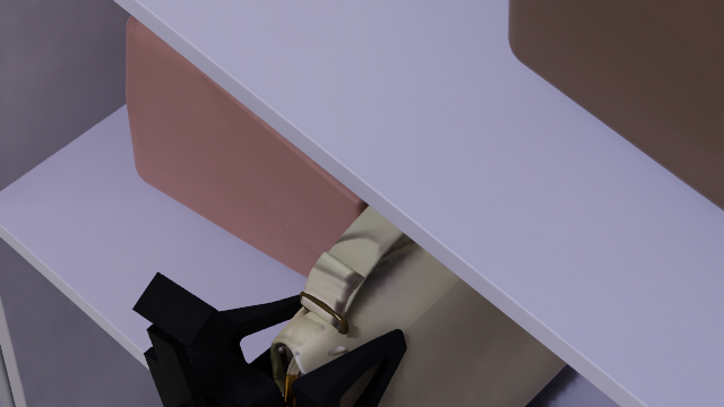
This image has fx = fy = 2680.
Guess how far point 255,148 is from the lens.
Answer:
1.49 meters.
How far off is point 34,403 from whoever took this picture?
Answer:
1.77 meters.
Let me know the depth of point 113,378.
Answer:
1.83 meters.
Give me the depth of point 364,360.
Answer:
1.34 meters.
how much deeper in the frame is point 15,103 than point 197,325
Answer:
0.31 meters.
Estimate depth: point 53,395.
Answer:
1.79 meters.
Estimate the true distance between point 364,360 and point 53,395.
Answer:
0.49 meters.
